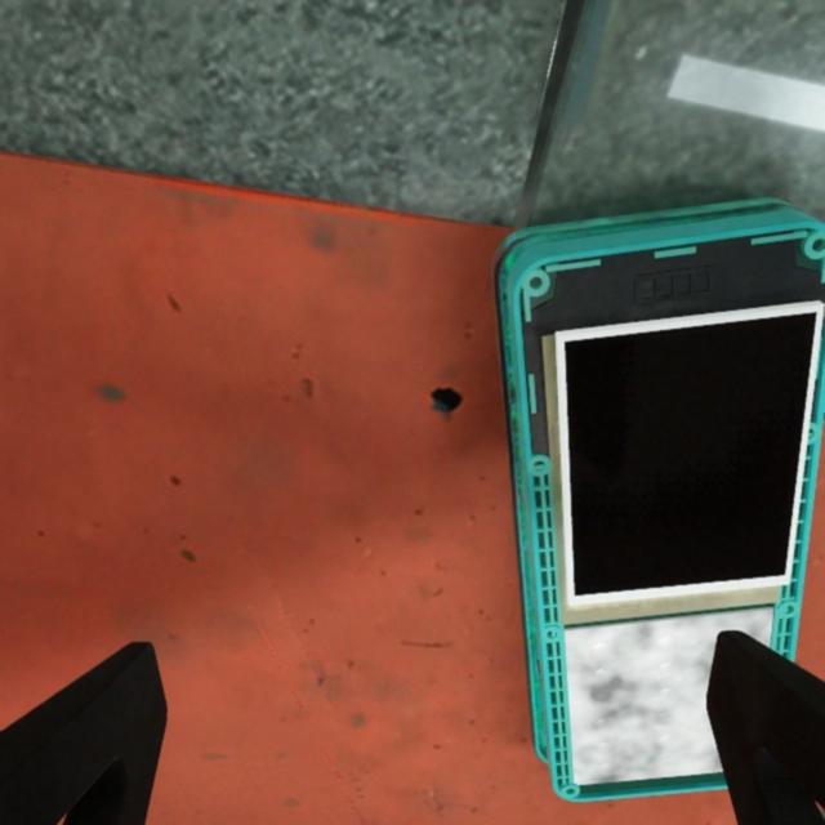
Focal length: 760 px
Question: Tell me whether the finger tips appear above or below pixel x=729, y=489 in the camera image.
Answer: below

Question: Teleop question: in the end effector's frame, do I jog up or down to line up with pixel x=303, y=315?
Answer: up

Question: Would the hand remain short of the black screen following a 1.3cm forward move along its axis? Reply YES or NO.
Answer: YES

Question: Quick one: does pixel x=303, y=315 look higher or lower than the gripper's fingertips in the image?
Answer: higher

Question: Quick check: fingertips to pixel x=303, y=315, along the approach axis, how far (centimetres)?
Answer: 4.7

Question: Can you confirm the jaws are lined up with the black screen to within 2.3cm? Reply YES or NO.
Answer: NO

